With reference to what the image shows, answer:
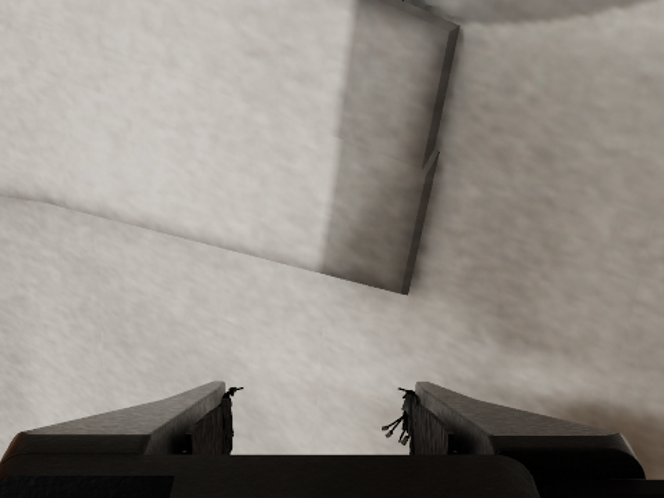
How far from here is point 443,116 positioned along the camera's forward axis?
0.707ft

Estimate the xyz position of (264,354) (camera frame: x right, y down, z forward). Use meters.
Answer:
(-0.018, 0.028, 0.274)

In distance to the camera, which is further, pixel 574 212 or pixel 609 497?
pixel 574 212

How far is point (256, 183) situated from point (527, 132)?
0.224ft

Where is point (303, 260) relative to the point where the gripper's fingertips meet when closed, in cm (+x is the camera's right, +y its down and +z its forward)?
(-0.4, -3.1, 3.3)

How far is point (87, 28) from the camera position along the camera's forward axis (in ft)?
0.82

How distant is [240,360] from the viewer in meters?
0.28

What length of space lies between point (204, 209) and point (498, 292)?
77 millimetres

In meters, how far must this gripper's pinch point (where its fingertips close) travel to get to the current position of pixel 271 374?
0.06

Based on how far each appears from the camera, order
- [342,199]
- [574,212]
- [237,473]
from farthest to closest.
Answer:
1. [342,199]
2. [574,212]
3. [237,473]

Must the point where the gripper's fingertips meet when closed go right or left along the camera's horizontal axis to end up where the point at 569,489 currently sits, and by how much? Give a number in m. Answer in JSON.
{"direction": "right", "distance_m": 0.033}

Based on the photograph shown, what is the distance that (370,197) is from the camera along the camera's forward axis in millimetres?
229

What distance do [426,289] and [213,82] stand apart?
2.71 inches

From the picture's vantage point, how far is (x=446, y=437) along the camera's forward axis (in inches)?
6.11

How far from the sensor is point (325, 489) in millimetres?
125

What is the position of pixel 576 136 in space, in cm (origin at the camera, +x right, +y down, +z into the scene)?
(4.8, -2.2, 20.3)

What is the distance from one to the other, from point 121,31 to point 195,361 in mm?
96

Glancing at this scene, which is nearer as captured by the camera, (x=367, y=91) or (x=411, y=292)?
(x=367, y=91)

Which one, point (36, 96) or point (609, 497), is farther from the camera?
point (36, 96)

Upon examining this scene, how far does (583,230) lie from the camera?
211 millimetres

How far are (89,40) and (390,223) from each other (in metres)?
0.09

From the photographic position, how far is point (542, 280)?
0.724 feet

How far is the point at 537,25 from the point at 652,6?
0.02 m

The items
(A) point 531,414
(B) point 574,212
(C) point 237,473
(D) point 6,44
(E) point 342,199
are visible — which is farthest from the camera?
(D) point 6,44

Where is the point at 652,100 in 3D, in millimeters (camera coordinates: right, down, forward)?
(60, -28, 192)

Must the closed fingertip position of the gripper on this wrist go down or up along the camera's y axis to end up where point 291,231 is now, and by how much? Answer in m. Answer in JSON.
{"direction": "up", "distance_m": 0.038}

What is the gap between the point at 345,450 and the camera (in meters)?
0.28
